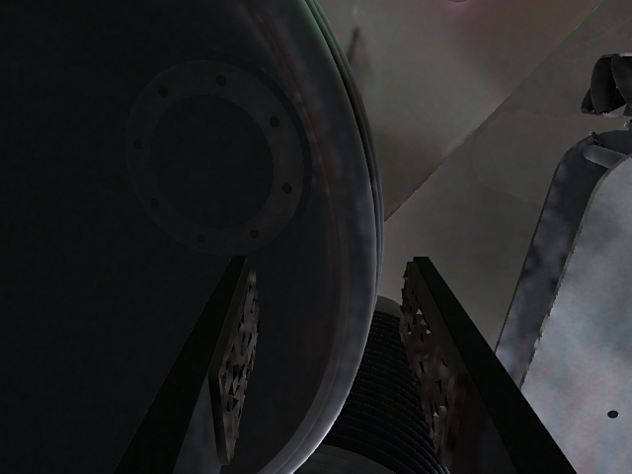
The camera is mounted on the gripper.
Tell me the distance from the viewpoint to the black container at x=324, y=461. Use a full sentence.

The black container at x=324, y=461 sits 405 mm from the camera.

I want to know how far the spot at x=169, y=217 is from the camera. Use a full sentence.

The range from the camera to the spot at x=169, y=217 is 355 mm.

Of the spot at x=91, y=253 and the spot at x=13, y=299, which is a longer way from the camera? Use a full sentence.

Between the spot at x=91, y=253 and the spot at x=13, y=299, the object deeper in the scene is the spot at x=91, y=253.

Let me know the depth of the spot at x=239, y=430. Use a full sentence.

The spot at x=239, y=430 has a depth from the camera of 198 mm.

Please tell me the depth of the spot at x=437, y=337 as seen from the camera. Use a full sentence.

Judging by eye, the spot at x=437, y=337 is 85 mm from the camera.

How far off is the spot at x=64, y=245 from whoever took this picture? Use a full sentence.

The z-distance from the camera to the spot at x=64, y=245 is 308 mm.

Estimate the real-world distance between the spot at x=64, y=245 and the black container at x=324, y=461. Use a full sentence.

The Euclidean distance from the spot at x=64, y=245 to the black container at x=324, y=461 measures 308 mm.

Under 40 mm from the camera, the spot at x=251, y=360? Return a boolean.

false

